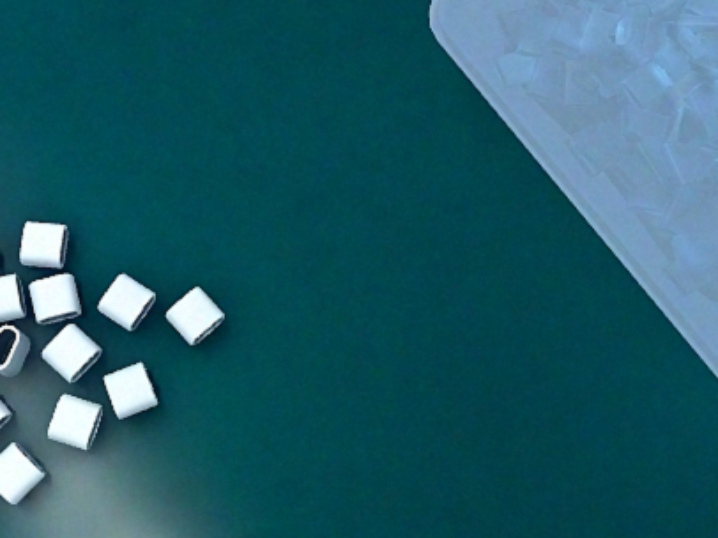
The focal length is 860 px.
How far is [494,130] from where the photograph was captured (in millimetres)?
227

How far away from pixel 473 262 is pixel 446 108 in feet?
0.135

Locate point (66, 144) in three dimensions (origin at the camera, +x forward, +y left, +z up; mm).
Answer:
(213, 74, 32)

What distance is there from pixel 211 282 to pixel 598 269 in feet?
0.309

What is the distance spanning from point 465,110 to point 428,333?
0.059m

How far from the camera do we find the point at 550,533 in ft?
0.656

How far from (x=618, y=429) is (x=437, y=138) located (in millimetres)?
82

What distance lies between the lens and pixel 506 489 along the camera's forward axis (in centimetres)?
20.2

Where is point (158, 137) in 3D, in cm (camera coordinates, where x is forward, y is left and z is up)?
(21.7, 5.1, 3.3)

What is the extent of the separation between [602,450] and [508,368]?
28 mm

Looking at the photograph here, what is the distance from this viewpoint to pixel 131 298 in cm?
19.8

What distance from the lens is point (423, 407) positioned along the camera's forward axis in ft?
0.672

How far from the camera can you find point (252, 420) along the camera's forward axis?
0.199 meters

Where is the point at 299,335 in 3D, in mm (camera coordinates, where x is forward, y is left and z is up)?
(206, 14, -16)

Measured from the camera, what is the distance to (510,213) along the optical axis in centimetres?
22.1

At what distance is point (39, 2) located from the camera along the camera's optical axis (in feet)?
0.734

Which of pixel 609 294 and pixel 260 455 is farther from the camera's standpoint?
pixel 609 294

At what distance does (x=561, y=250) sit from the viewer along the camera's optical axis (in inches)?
8.65

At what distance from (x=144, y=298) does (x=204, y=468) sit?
0.138 ft

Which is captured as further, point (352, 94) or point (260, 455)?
point (352, 94)
